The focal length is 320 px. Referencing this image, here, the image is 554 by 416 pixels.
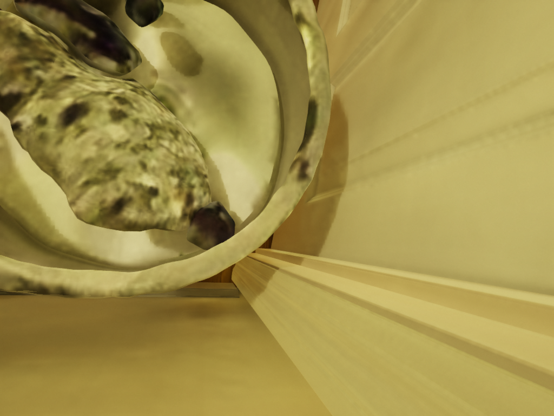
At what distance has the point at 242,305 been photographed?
57.0 centimetres

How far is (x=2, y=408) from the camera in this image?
210 mm

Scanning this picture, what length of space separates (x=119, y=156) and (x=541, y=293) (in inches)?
13.62

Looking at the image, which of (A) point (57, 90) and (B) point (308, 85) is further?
(B) point (308, 85)

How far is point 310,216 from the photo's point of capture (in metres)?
0.56

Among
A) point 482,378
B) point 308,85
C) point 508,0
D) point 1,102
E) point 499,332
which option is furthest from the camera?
point 308,85

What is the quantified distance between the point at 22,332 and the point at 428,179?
1.507 feet

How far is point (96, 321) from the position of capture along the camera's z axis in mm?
422

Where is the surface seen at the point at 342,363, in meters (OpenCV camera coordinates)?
(0.039, 0.094, 0.193)

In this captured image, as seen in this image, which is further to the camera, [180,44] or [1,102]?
[180,44]

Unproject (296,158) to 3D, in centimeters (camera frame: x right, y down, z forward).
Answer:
(2.0, -5.0, 32.2)

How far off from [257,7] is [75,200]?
1.101ft

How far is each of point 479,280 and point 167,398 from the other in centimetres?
23.2

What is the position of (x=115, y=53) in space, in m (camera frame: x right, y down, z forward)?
(-0.182, -0.174, 0.361)

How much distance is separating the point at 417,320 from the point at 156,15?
0.39 meters

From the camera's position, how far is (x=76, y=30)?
1.133 ft

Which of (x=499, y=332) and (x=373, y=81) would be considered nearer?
(x=499, y=332)

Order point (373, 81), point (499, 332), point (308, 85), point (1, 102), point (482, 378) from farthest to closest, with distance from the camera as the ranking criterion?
point (373, 81), point (308, 85), point (1, 102), point (499, 332), point (482, 378)

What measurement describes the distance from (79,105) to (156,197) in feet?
0.37

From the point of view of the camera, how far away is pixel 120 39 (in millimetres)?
370

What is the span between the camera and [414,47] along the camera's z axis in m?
0.35

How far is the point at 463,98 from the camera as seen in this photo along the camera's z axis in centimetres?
25.7

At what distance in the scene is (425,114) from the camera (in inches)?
11.89
